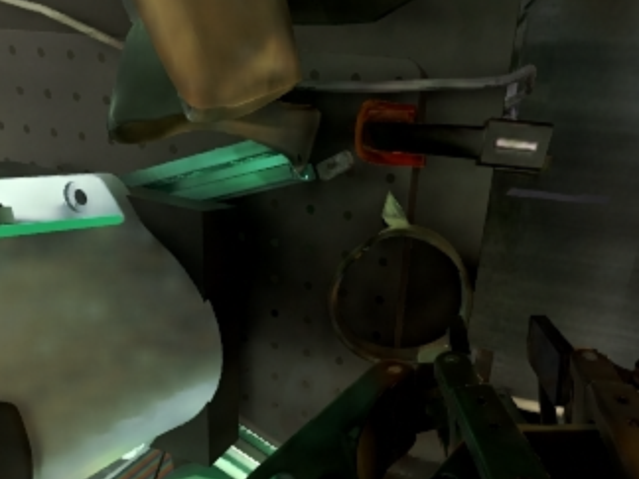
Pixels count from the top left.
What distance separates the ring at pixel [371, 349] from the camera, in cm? 22.4 centimetres
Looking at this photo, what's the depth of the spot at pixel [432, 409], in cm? 10.8 centimetres
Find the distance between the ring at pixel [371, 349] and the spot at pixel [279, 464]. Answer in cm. 15.3 centimetres
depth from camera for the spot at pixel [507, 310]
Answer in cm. 96.8 centimetres
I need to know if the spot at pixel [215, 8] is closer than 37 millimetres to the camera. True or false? False
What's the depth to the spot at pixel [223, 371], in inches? 10.2 inches
